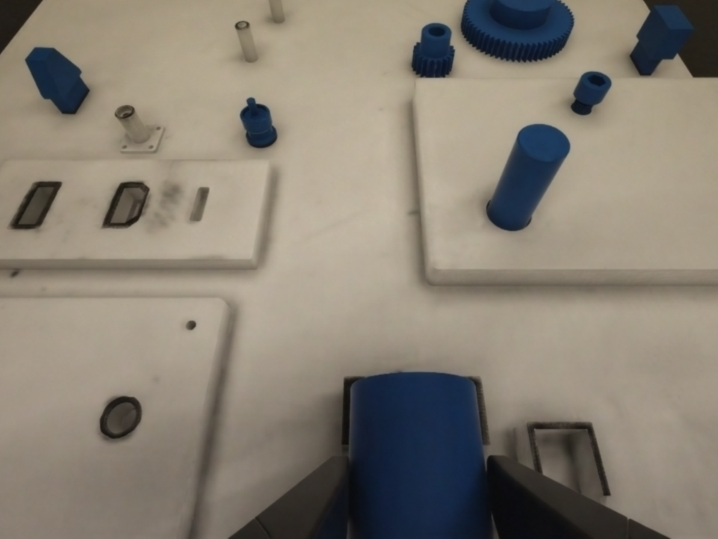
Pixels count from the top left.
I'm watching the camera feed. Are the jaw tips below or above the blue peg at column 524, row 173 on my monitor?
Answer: Below
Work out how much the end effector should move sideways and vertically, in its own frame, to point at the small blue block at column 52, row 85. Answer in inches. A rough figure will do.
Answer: left by 6, up by 5
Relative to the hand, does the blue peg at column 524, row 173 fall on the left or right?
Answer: right
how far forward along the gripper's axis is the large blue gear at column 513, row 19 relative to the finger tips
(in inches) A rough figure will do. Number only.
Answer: 5
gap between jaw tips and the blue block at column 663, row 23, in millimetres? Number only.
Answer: 237
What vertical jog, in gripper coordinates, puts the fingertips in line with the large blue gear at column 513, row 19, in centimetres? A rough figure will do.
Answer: up by 18
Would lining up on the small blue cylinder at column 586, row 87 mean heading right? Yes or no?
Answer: Yes
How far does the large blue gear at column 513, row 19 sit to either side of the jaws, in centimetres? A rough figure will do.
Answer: right by 7
